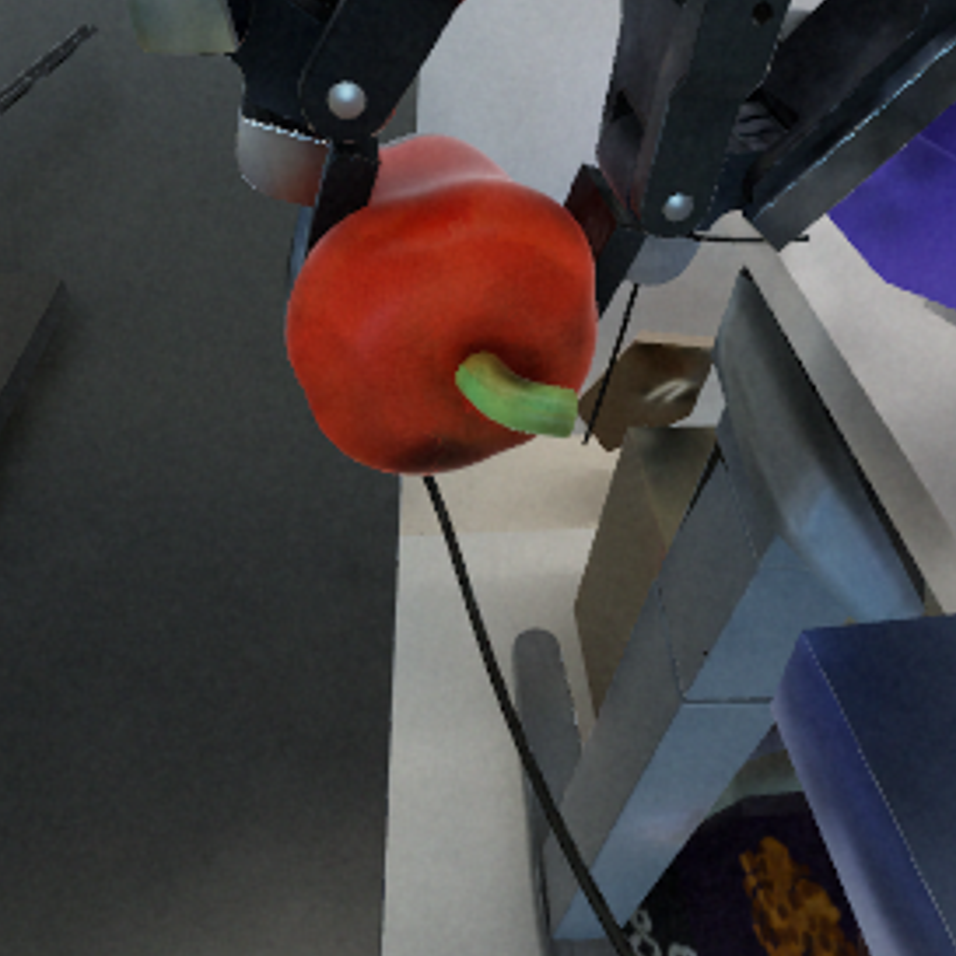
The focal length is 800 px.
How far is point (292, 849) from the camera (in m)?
0.239
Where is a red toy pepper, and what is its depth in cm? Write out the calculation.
Pixel: (393, 358)
Edge pixels: (361, 461), (540, 192)
Span in the image = √((540 - 361)² + (461 - 192)²) = 323 px
Real span ≈ 4.8 cm
Distance = focal length · real span / span in the image = 800 · 4.8 / 323 = 11.9 cm
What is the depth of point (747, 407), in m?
0.354
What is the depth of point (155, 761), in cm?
25.1
